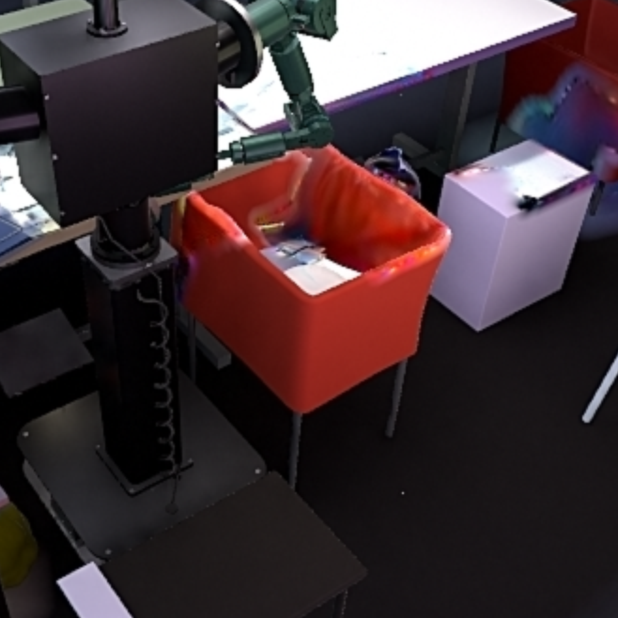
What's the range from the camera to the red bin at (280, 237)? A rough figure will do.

Roughly 2.7 m from the viewpoint.

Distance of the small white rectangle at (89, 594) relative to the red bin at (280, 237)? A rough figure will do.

I'd say 1.2 m.

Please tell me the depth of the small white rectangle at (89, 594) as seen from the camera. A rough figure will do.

Depth: 1.9 m.

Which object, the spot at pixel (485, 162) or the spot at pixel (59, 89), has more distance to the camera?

The spot at pixel (485, 162) is farther.

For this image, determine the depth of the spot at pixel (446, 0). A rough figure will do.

Roughly 3.3 m from the viewpoint.

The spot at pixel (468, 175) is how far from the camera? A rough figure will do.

Its depth is about 3.1 m.

